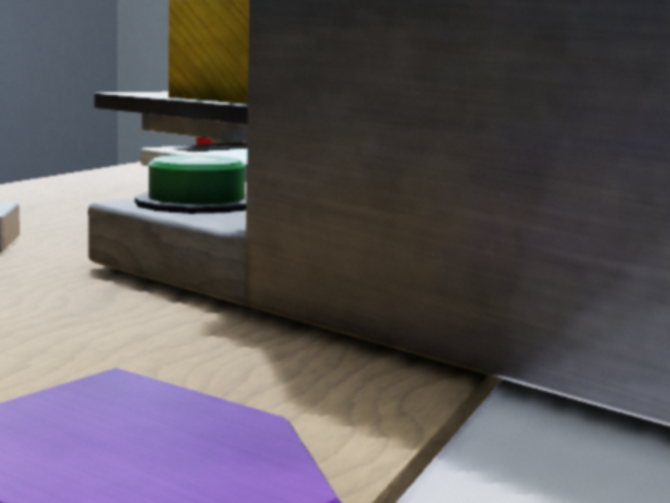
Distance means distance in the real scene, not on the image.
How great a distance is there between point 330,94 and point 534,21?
0.054 meters

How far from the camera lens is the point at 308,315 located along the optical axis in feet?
0.798

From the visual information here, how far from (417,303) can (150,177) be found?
0.108 metres

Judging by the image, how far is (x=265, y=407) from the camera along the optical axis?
0.195m

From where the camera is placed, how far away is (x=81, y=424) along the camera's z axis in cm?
15.0

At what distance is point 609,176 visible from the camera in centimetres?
18.6

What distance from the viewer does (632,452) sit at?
18.0 cm

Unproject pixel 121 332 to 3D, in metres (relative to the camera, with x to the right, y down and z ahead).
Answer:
(-0.049, 0.019, 0.241)

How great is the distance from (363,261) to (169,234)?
69 millimetres

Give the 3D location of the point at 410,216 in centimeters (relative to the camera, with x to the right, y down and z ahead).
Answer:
(1.6, -0.7, 21.8)

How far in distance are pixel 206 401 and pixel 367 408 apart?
0.044 metres

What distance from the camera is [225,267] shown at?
0.261m

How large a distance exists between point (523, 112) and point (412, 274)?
0.142ft

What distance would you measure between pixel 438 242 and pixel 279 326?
54 millimetres

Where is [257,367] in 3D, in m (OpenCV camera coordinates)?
(-0.016, 0.024, 0.218)

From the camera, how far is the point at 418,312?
0.722 feet

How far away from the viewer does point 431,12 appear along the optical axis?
0.208 metres

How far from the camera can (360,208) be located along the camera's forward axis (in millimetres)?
228
